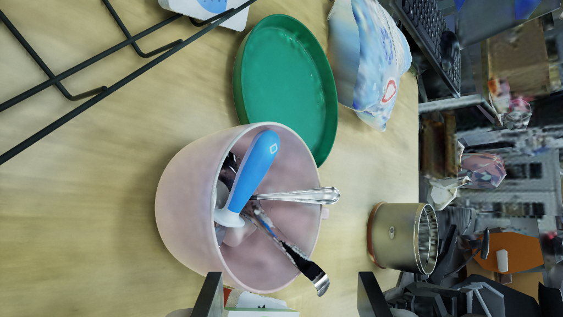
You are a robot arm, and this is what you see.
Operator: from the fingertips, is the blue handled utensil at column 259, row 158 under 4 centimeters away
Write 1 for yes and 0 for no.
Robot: 0
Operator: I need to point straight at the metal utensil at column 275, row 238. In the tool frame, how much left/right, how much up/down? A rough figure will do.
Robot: 1 centimeter left, 2 centimeters down
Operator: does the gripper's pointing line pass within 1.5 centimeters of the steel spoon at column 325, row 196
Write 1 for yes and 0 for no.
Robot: 0
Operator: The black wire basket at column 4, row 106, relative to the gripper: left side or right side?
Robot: left
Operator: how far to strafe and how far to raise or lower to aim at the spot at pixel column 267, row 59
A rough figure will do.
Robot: 2 centimeters left, 14 centimeters up
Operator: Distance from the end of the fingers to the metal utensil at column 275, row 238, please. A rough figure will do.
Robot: 10 centimeters
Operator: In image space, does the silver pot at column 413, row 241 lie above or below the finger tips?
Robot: above
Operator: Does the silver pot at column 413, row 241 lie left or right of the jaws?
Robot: right
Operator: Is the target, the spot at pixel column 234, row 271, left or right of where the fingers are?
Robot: left
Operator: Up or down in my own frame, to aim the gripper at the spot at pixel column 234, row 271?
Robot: down
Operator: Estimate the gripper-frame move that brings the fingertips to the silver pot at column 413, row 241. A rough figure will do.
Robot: 20 centimeters right, 12 centimeters down, 31 centimeters forward
